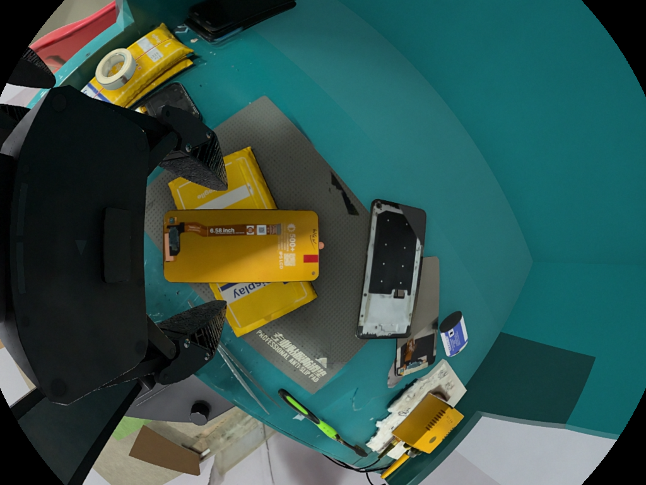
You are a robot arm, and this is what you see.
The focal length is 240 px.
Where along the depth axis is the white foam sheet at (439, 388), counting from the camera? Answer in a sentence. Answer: I'd say 297 millimeters.
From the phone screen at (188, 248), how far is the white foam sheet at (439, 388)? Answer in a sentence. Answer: It comes to 384 millimeters.
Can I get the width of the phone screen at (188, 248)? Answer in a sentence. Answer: I'd estimate 70 millimeters.
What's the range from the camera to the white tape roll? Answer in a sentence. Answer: The depth is 149 millimeters.
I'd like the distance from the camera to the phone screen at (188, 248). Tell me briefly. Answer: Roughly 210 millimeters.
